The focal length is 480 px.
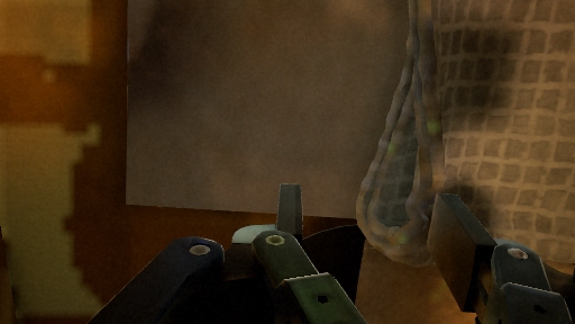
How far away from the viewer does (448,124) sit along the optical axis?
8.38 inches

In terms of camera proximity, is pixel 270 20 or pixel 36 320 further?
pixel 36 320

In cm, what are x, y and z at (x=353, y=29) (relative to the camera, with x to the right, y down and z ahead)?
(3.0, -6.1, 22.1)

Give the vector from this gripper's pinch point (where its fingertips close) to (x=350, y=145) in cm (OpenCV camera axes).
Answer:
(0.6, -2.6, 7.4)

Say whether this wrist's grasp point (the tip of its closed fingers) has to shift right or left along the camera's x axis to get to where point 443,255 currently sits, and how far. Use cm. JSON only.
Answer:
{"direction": "right", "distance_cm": 2.3}

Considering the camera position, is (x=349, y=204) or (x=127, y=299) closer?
(x=127, y=299)

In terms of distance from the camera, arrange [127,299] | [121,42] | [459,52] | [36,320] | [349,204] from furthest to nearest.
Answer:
[36,320]
[349,204]
[121,42]
[459,52]
[127,299]

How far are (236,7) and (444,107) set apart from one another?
10.0 cm

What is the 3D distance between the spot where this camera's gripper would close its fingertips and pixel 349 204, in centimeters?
8.8

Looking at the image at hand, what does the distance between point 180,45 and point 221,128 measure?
43 millimetres

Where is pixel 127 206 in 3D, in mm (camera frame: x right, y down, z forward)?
(-87, 24, 261)

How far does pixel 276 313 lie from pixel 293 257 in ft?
0.050

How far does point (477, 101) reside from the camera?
21.8 centimetres

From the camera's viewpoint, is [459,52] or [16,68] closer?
[459,52]

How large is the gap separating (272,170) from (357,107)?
53mm

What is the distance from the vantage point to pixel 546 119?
0.732ft

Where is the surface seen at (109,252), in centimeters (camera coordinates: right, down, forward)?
(-10.1, 5.1, 27.0)

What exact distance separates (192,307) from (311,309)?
0.039 meters

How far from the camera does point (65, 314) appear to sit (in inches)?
11.18

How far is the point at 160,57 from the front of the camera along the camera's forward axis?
0.213 m

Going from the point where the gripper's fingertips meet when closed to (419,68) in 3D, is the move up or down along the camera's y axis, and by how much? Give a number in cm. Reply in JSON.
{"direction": "up", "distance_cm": 5.3}

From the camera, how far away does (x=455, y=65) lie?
0.201 m

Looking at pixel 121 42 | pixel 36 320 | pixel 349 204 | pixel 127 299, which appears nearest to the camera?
pixel 127 299

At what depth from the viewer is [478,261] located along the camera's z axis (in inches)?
5.14

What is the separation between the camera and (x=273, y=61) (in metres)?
0.221

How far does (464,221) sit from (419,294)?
110mm

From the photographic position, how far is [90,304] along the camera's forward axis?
0.282m
